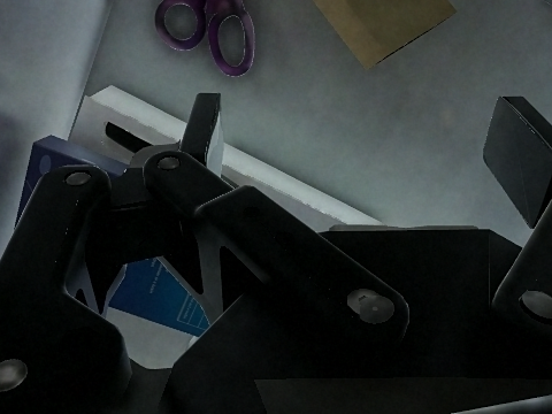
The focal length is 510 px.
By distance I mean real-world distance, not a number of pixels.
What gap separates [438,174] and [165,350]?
0.243m

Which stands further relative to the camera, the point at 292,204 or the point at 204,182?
the point at 292,204

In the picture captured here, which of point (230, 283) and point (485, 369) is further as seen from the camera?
point (230, 283)

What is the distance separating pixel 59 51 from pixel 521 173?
0.759ft

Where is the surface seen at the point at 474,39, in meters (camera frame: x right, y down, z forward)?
(0.119, -0.100, 0.307)

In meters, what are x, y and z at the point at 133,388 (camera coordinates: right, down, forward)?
(-0.021, 0.027, 0.077)

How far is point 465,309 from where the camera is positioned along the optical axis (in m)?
0.082

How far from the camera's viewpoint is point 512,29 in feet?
1.000

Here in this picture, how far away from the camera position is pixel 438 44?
0.309 meters

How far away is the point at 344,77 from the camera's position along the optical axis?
0.317m

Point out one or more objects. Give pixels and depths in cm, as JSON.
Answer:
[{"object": "purple scissors", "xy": [229, 9], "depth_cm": 27.9}]

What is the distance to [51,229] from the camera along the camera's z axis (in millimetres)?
93

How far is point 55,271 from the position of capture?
84 mm

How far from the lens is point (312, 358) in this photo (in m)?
0.074

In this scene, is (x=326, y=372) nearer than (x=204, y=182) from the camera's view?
Yes

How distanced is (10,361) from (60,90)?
0.254 metres

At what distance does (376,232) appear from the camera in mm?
97
